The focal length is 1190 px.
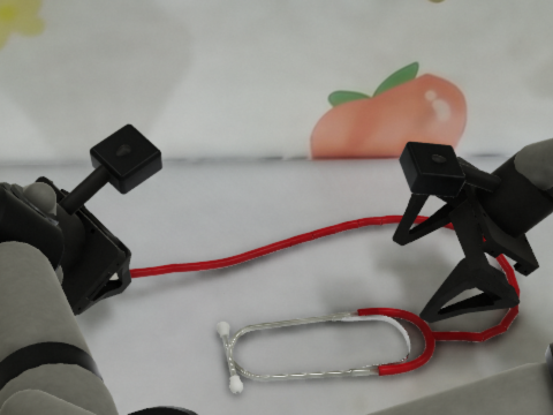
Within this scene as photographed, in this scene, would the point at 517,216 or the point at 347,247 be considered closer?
the point at 517,216

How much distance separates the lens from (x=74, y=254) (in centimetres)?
90.2

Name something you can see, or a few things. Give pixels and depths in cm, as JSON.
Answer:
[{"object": "red stethoscope", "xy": [418, 361], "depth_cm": 103.7}, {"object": "stethoscope hose", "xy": [333, 231], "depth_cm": 112.9}]

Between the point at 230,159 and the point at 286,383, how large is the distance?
0.27m

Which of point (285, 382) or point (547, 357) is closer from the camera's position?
point (547, 357)

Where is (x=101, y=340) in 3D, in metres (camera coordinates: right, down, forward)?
(-0.149, 0.114, 1.013)

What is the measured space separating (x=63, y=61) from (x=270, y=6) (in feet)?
0.62

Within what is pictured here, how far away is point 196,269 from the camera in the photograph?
1056mm

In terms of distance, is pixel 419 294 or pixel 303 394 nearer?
pixel 303 394

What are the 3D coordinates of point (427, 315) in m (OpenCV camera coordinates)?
(0.128, 0.091, 1.010)

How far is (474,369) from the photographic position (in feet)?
3.45

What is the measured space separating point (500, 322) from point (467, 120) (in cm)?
22.0

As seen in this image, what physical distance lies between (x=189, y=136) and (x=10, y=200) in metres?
0.42

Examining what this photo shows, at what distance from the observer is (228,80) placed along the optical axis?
110.4 centimetres

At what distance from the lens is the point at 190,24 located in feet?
3.44

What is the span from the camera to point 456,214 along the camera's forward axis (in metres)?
0.99

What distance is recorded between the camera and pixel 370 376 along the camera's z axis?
102.9cm

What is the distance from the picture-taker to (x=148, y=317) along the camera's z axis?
3.402 ft
